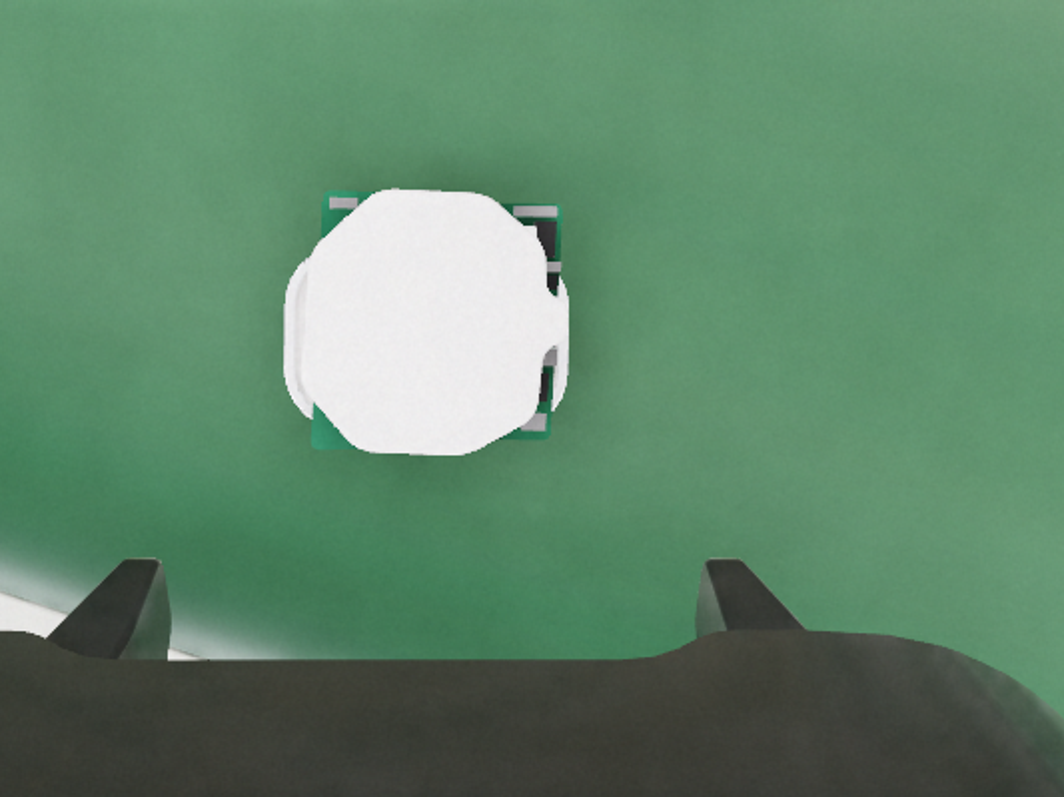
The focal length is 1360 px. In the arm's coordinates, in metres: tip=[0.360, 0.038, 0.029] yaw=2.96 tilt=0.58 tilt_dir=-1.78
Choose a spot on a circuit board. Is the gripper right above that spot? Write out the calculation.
Circuit board: at (414, 352)
Spot straight below the gripper: (429, 505)
Gap right in the image ≈ -0.003 m
Gap up in the image ≈ 0.028 m
Image right, in the arm's axes = (cos(yaw), sin(yaw)) = (cos(2.96), sin(2.96)) = (-0.984, 0.181)
Image up, in the arm's axes = (-sin(yaw), cos(yaw)) = (-0.181, -0.984)
Move = gap right × image right + gap up × image up = -0.003 × (-0.984, 0.181) + 0.028 × (-0.181, -0.984) = (-0.002, -0.028) m
Target = tip + move = (0.360, 0.038) + (-0.002, -0.028) = (0.358, 0.010) m
Length of the move = √((-0.002)² + (-0.028)²) = 0.028 m
Lined up (within 0.02 m)? 0.028 ≥ 0.02, so no
